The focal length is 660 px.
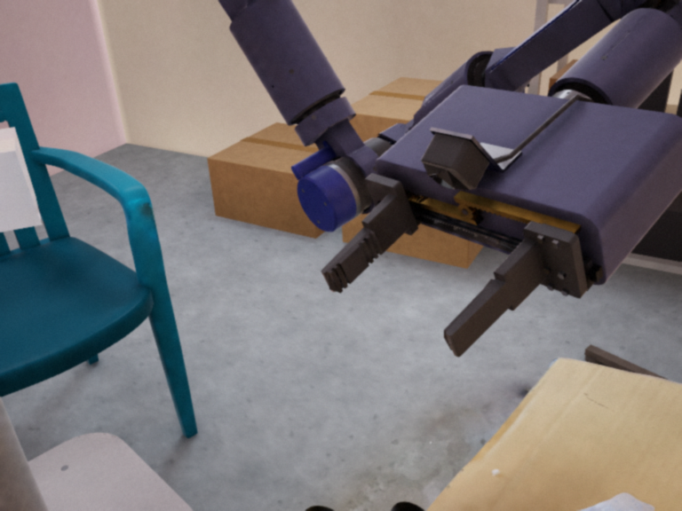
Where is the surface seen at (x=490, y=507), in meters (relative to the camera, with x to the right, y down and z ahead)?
(0.112, 0.188, 0.493)

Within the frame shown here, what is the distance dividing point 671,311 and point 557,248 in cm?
197.3

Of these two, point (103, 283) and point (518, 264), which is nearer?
point (518, 264)

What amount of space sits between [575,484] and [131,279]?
1.160 meters

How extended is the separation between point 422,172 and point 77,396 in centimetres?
168.5

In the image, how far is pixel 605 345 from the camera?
1907mm

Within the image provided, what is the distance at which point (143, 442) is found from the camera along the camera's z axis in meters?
1.644

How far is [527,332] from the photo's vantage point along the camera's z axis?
77.89 inches

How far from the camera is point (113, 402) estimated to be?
5.837 feet

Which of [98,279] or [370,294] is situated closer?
[98,279]

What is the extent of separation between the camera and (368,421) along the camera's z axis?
1.674 metres

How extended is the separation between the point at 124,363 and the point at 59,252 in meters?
0.461

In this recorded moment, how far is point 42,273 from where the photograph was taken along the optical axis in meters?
1.528

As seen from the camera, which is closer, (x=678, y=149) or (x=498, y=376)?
(x=678, y=149)

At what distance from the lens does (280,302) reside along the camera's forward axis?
7.136ft

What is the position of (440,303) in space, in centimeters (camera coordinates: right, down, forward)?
(32.0, 15.7, 213.2)

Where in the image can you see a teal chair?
(81,285)

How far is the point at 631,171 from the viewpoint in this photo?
31.1cm
